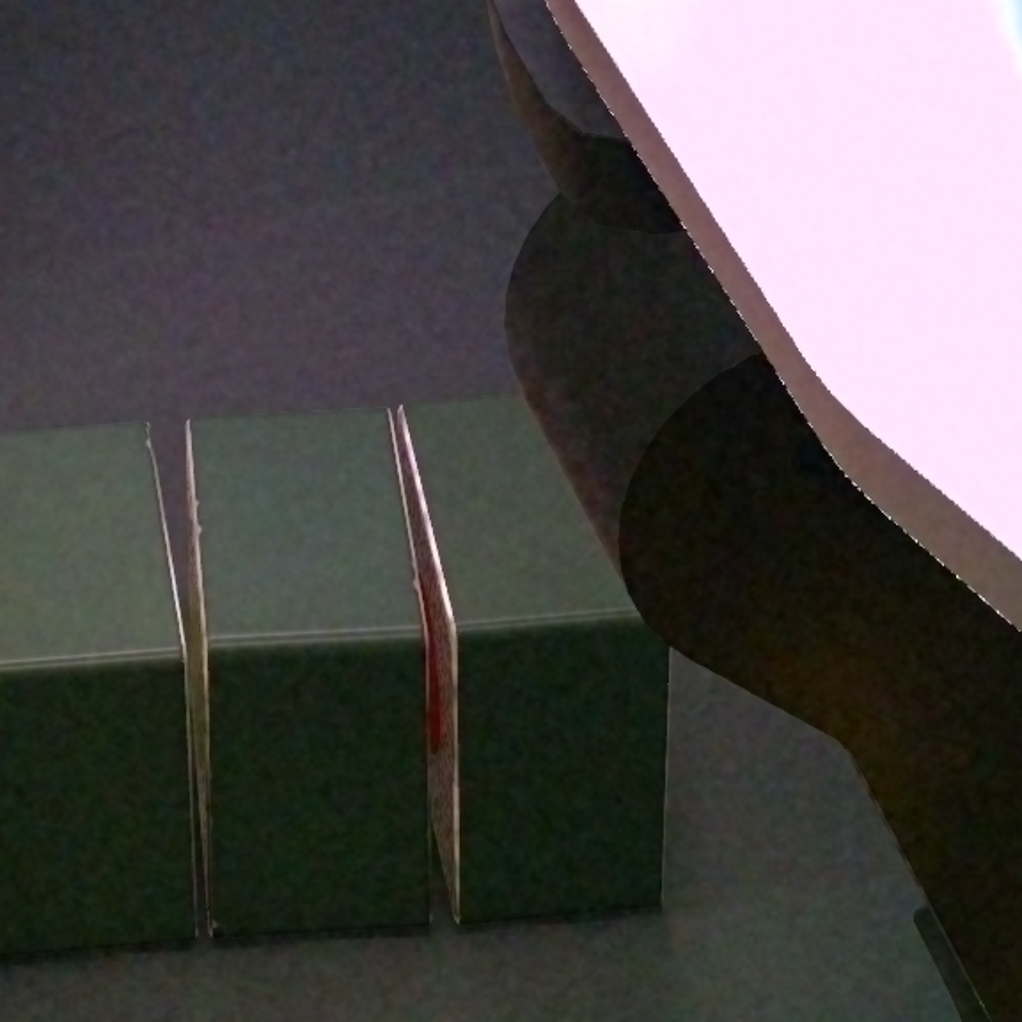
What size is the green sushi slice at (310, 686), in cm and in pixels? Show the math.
True size ≈ 5.2 cm
Opposite edges: (295, 411), (324, 933)
Size in the image = √((324 - 295)² + (933 - 411)²) = 523 px
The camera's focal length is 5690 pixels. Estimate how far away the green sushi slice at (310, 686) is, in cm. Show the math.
Depth = focal length × true size / size in the image = 5690 × 5.2 / 523 = 56.6 cm
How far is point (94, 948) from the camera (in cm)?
55.9
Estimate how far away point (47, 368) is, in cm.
63.6
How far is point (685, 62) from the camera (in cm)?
21.4
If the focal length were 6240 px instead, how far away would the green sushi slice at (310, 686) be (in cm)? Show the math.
Depth = focal length × true size / size in the image = 6240 × 5.2 / 523 = 62.0 cm
